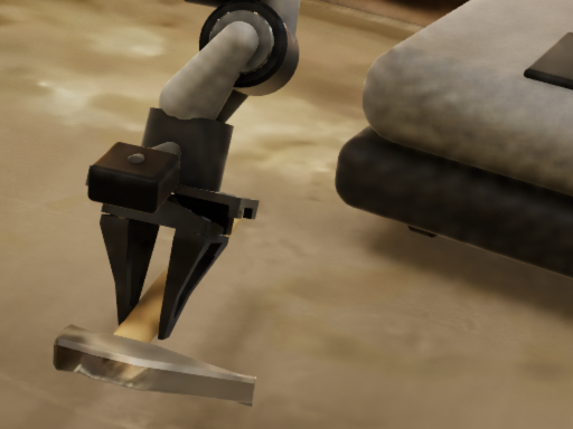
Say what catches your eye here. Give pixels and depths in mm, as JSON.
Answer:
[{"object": "hammer", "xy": [80, 348], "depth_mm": 675}]

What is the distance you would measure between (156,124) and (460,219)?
332mm

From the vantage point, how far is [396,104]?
926 mm

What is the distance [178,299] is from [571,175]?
13.93 inches

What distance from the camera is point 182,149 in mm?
695

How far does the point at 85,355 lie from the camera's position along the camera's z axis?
674mm

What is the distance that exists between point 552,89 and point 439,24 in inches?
6.73

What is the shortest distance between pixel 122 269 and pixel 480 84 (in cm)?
36.0

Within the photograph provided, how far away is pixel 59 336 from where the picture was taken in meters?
0.679

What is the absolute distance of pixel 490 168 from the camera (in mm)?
920

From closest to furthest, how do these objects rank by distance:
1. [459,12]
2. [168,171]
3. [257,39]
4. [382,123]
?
1. [168,171]
2. [257,39]
3. [382,123]
4. [459,12]

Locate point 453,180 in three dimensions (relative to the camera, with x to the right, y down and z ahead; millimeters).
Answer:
(143, -29, 927)

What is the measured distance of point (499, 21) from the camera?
104.6 cm

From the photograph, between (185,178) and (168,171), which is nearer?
(168,171)

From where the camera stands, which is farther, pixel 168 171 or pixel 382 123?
pixel 382 123

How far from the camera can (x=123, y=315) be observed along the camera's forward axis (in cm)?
71.8

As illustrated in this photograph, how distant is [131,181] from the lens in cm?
61.6

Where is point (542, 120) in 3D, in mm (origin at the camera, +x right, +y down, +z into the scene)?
(208, -77, 876)
